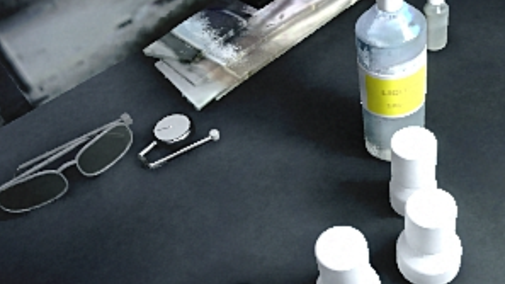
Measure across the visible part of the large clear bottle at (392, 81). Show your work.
True size ≈ 4.5 cm
Opposite edges: (358, 81), (425, 81)
Apparent size = 425 − 358 = 67 px
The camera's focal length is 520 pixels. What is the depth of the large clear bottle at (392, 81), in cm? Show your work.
Distance from the camera = focal length × true size / apparent size = 520 × 4.5 / 67 = 34.9 cm
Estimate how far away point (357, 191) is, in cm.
39.4
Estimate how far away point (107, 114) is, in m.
0.504
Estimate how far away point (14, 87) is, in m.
0.571
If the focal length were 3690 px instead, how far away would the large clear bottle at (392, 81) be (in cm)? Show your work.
Distance from the camera = focal length × true size / apparent size = 3690 × 4.5 / 67 = 247.8 cm
